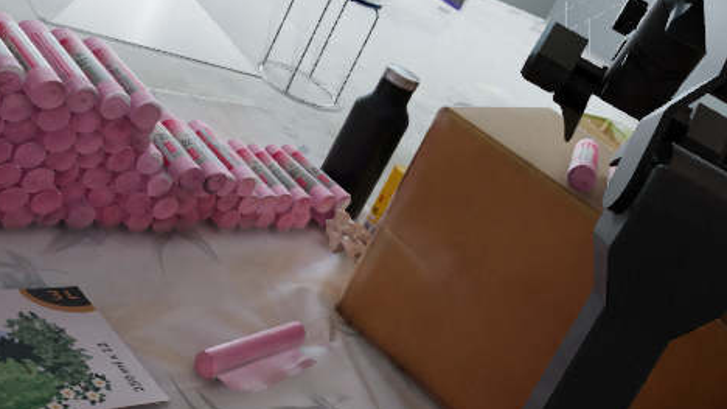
foreground pick, the pink roll located at (266, 350) vs the black bottle located at (365, 162) = The pink roll.
object width the pink roll located at (266, 350) = 0.051 metres.
